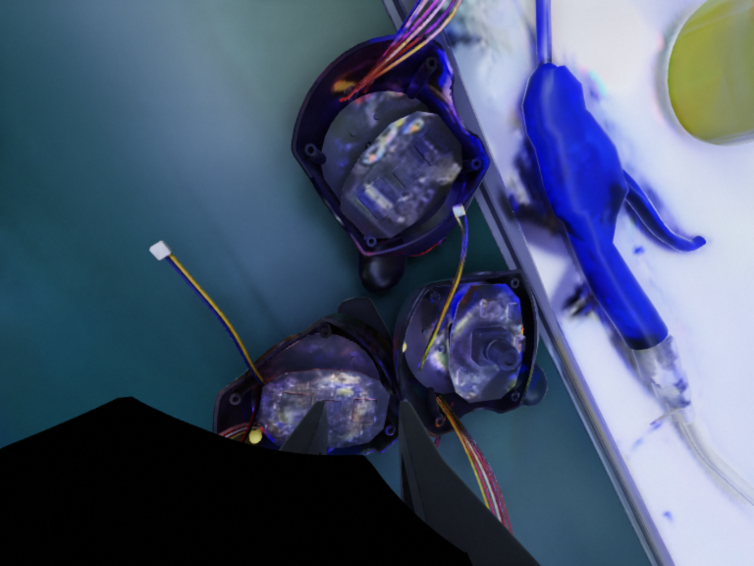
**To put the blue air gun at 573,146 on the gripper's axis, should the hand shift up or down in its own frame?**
up

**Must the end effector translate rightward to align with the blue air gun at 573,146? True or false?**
true

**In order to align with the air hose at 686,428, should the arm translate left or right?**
right

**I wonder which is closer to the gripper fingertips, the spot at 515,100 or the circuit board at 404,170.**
the circuit board at 404,170

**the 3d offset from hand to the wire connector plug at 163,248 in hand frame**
left by 2.6 inches, up by 1.8 inches, forward by 1.2 inches

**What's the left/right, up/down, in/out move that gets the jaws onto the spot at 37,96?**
left by 5.8 inches, up by 3.4 inches, forward by 4.2 inches

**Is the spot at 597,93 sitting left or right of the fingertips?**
right

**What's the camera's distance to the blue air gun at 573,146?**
7.8 inches

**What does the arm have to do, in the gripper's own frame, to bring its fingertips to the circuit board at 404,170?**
right by 0.7 inches, up by 2.1 inches, forward by 3.9 inches

